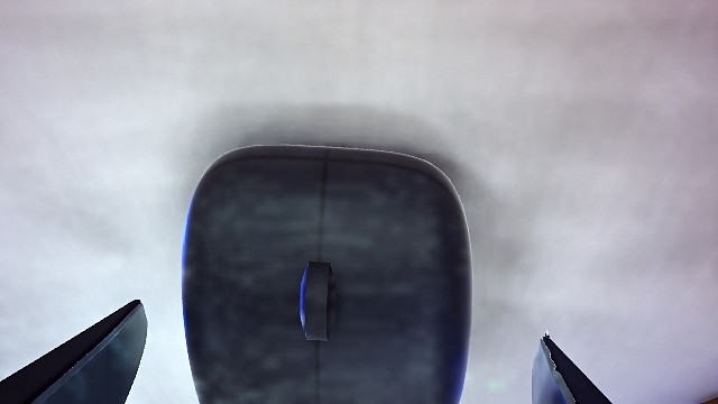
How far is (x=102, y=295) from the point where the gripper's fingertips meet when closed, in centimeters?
6.8

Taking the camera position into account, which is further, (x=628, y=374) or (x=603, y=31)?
(x=628, y=374)

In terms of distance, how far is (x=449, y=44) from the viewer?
0.076m

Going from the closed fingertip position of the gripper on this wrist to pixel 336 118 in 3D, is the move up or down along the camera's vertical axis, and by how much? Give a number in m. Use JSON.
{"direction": "up", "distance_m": 0.046}

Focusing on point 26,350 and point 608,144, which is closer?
point 608,144

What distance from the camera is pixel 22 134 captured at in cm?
9.4

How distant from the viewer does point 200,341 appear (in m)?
0.088

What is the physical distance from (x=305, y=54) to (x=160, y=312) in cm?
9.1

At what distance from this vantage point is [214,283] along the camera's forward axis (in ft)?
0.272

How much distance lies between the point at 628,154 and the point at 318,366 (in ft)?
0.225

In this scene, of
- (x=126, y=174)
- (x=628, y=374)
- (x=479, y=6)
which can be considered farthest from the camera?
(x=628, y=374)

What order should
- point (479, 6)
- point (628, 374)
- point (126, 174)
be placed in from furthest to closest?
1. point (628, 374)
2. point (126, 174)
3. point (479, 6)

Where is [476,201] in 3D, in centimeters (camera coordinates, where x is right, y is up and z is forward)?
(2.4, 0.0, 9.8)

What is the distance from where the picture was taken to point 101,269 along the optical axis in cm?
12.2

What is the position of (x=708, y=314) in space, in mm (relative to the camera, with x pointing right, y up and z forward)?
(86, -28, 118)

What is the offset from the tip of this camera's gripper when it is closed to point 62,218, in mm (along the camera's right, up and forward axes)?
(-63, 27, 2)

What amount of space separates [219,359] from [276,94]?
4.9 centimetres

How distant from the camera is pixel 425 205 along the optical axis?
80 millimetres

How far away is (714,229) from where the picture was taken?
0.099 metres

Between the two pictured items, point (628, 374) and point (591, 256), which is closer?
point (591, 256)

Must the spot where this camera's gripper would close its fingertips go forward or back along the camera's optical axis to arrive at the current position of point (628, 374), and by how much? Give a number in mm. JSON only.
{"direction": "forward", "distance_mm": 31}

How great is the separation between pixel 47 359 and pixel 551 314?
0.112 m

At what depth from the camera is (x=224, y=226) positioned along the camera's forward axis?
3.20 inches

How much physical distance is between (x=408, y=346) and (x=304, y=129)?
0.043 meters

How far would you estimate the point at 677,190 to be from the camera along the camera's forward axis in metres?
0.092

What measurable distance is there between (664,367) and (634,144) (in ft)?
0.276

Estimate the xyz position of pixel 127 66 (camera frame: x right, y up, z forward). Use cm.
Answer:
(-4.0, 2.3, 8.3)
